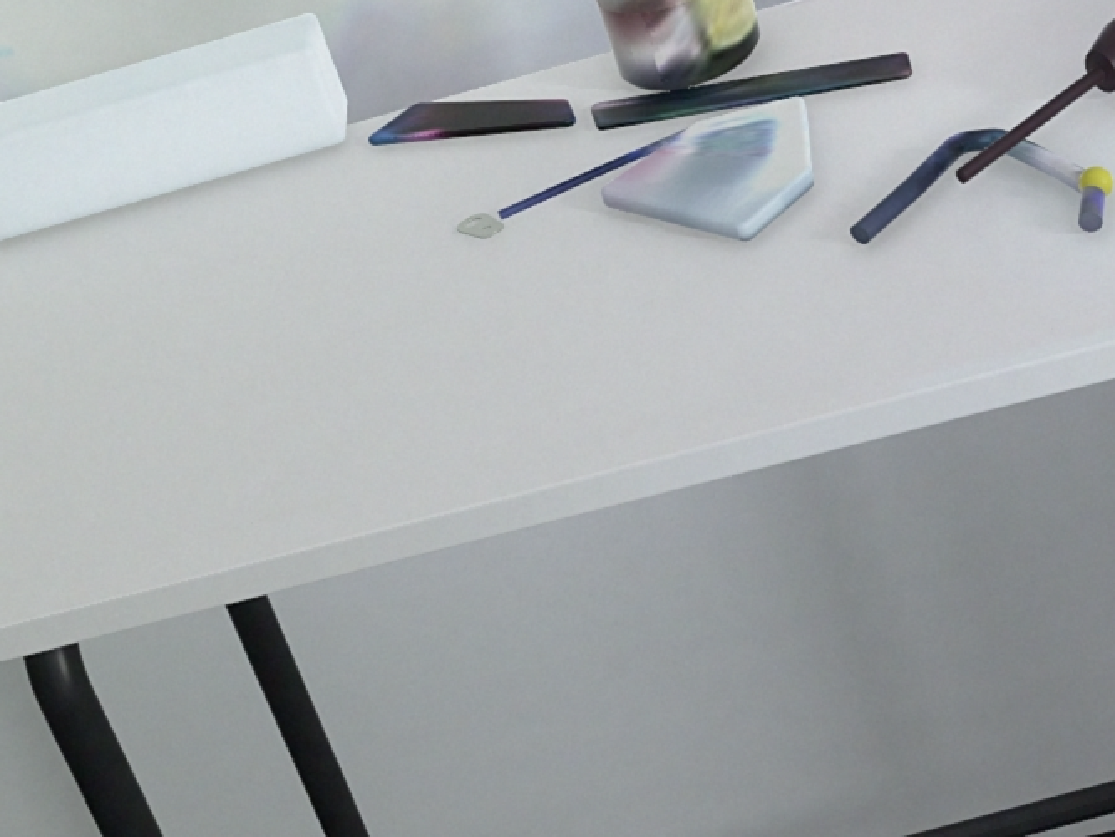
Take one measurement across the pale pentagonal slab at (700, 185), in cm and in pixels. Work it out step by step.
Real span ~ 8.9 cm
Edges: (612, 208), (811, 158)
Span in the image = sqrt((811 - 612)**2 + (208 - 158)**2) = 205 px
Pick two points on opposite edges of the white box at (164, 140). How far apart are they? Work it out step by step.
Real span ~ 6.6 cm
Edges: (142, 62), (179, 189)
Span in the image = sqrt((179 - 142)**2 + (189 - 62)**2) = 132 px
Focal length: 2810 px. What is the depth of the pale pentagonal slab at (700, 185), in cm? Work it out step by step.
Depth = focal length * real span / span in the image = 2810 * 8.9 / 205 = 122.0 cm
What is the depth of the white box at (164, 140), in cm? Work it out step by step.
Depth = focal length * real span / span in the image = 2810 * 6.6 / 132 = 140.5 cm
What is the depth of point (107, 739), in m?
1.113
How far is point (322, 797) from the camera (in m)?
1.503
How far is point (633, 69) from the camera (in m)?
1.293
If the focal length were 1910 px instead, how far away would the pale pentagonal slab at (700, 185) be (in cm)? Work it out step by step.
Depth = focal length * real span / span in the image = 1910 * 8.9 / 205 = 82.9 cm
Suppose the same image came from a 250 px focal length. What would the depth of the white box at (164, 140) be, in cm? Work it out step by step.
Depth = focal length * real span / span in the image = 250 * 6.6 / 132 = 12.5 cm
